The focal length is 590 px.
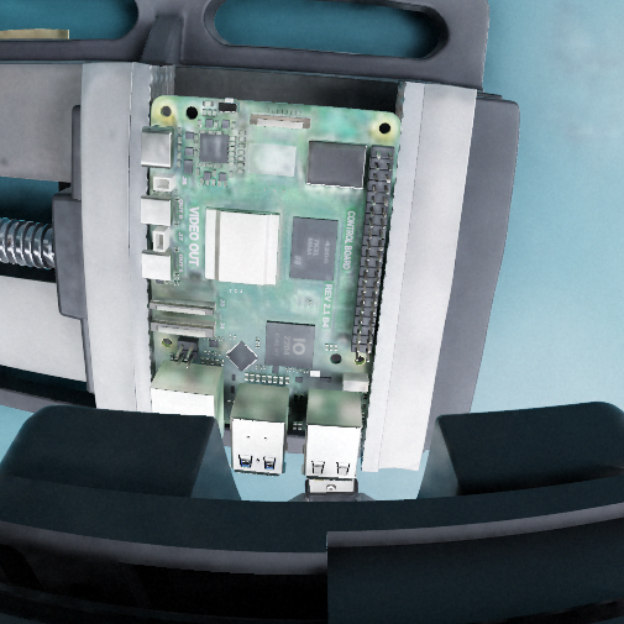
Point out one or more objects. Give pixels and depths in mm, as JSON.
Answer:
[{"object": "green circuit board", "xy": [271, 230], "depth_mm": 132}]

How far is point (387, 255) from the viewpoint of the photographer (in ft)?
0.437

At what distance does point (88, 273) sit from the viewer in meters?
0.139

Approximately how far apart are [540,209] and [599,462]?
153mm

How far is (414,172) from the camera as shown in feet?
0.411

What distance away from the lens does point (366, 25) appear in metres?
0.163

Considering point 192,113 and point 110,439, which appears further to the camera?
point 192,113

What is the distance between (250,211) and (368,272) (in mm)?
30

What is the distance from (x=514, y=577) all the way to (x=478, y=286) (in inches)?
4.35

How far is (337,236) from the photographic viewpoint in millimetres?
133

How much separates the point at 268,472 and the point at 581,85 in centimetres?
15.1

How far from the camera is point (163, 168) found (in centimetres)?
12.8

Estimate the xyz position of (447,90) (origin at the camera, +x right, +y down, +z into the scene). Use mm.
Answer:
(29, -47, 117)

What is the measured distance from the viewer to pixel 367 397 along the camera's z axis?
15.2cm

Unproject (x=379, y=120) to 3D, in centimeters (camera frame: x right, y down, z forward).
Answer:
(1.5, -4.1, 12.1)

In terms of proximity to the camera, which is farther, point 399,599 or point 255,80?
point 255,80

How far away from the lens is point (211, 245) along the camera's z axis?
0.134 metres
